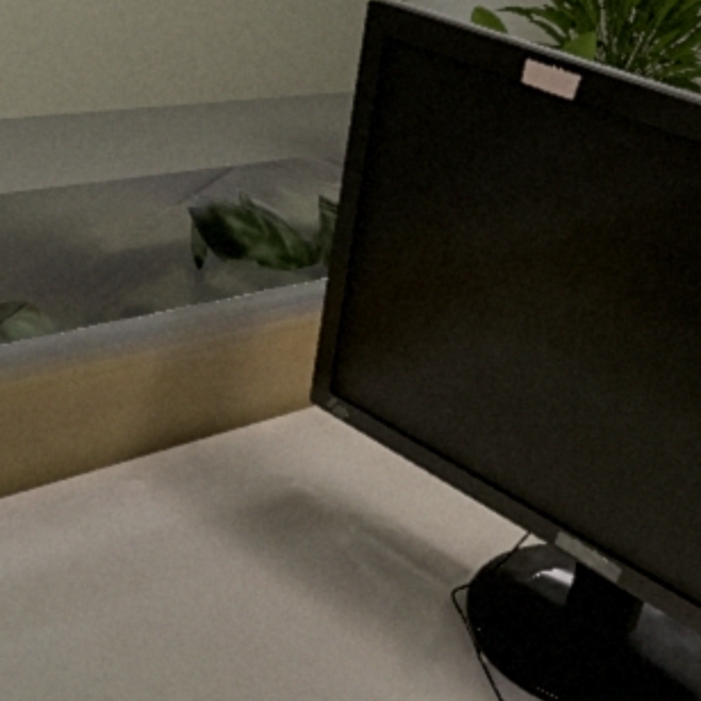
depth reading for the spot at (467, 572) (centimeters) = 101.2
further back: the spot at (378, 26) or the spot at (385, 474) = spot at (385, 474)
the spot at (335, 178) or the spot at (561, 515) farther away = spot at (335, 178)
lens-to-spot at (162, 604) distance (centimeters) = 91.4
distance camera to the spot at (253, 358) (centimeters) = 119.0
the spot at (253, 358) ↔ the spot at (335, 178) distance (centimeters) = 110.2
